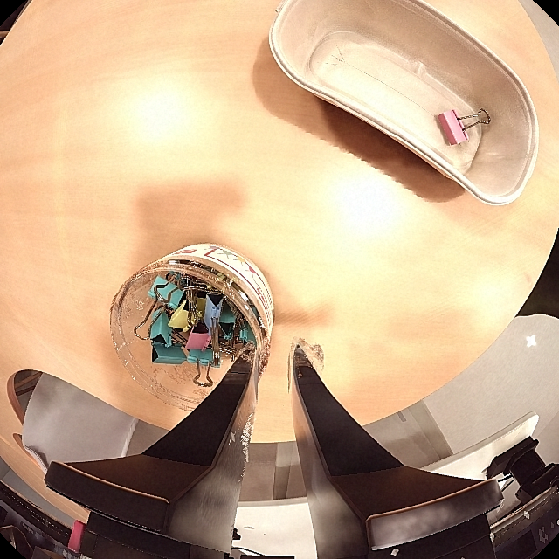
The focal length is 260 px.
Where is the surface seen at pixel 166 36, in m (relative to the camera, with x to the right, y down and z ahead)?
(-0.096, -0.206, 0.136)

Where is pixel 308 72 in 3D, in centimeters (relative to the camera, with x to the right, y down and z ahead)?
(2.1, -14.9, 14.5)

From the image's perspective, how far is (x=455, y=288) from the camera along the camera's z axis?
0.187 metres

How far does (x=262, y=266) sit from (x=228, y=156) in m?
0.084

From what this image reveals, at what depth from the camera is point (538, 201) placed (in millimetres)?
156

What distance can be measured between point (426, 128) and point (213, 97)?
16.0 cm

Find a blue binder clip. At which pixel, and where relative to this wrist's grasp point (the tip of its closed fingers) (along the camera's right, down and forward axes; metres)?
[210,323], offset (-0.043, 0.000, 0.068)

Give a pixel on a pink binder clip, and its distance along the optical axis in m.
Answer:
[448,118], 0.135 m

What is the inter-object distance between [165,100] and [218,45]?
0.061m

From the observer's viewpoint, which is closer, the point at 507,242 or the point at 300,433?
the point at 300,433

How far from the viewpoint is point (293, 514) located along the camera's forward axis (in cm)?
30.8

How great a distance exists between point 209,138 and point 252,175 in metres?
0.044

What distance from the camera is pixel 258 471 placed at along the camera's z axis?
1.361 m

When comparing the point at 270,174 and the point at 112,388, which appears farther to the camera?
the point at 112,388

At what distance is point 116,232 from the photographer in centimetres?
18.7

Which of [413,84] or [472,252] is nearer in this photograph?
[413,84]

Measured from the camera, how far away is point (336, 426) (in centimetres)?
5.5

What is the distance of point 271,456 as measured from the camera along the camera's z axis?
1302 millimetres

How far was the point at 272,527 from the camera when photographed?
0.332 metres
